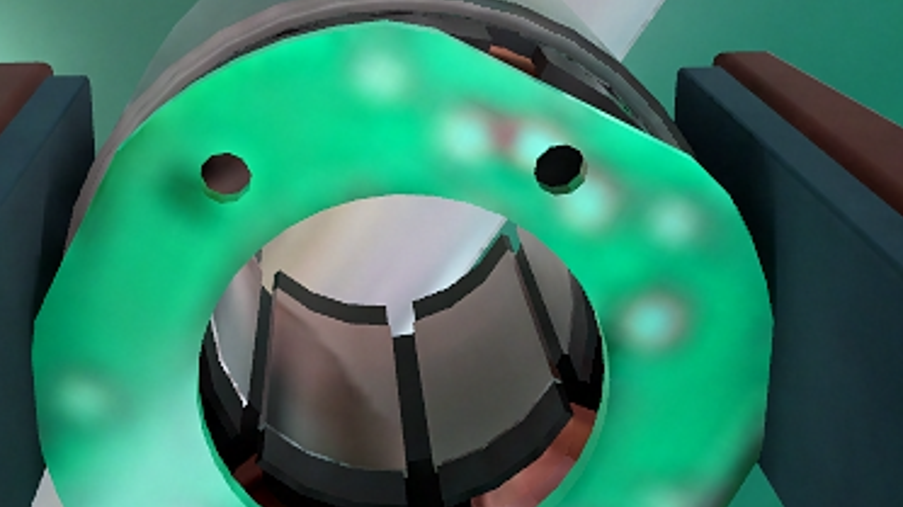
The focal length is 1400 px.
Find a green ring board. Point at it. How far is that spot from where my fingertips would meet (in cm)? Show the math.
Where the fingertips would meet: at (382, 188), depth ≈ 10.8 cm
Green ring board: at (685, 321), depth ≈ 8.2 cm
Forward = object depth − fingertip depth = 8.2 − 10.8 = -2.6 cm
Right of the fingertips ≈ 1.7 cm
Down from the fingertips ≈ 0.7 cm
Distance = √(forward² + right² + down²) = √((-2.6)² + 1.7² + 0.7²) = 3.2 cm
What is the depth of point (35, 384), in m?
0.083
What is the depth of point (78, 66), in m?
0.199
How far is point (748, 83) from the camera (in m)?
0.096
